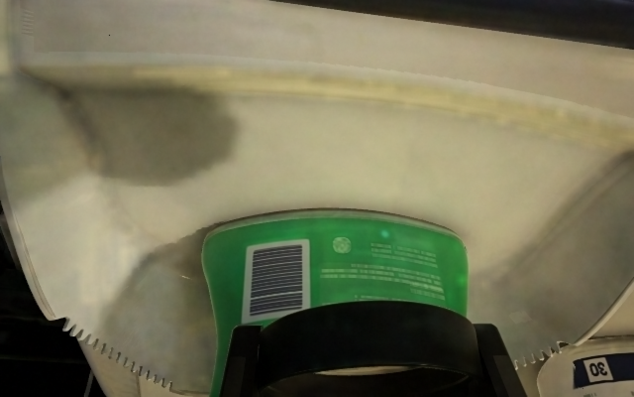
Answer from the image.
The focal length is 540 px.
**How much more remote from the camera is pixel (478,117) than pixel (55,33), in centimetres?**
Around 3.8 centimeters

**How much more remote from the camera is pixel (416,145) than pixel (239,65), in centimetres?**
Around 4.1 centimeters

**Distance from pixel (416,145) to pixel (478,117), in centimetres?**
Around 2.6 centimeters

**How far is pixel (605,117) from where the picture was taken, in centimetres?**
Around 19.2 centimeters

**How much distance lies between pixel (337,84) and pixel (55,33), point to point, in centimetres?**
Around 8.9 centimeters

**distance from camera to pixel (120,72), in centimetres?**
Around 17.7 centimeters

